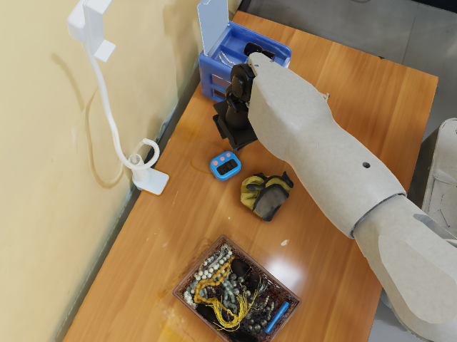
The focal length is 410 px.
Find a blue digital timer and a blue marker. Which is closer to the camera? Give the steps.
Blue digital timer: pixel (227, 169), depth ≈ 97.8 cm
Blue marker: pixel (269, 328), depth ≈ 83.0 cm
Compare the depths: 83.0 < 97.8
Answer: blue marker
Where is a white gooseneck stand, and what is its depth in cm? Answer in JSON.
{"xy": [151, 181], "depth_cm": 97.6}
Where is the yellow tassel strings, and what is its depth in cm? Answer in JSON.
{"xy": [235, 317], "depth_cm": 82.4}
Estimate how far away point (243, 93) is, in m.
0.692
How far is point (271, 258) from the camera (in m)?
0.913
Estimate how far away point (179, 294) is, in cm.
84.8
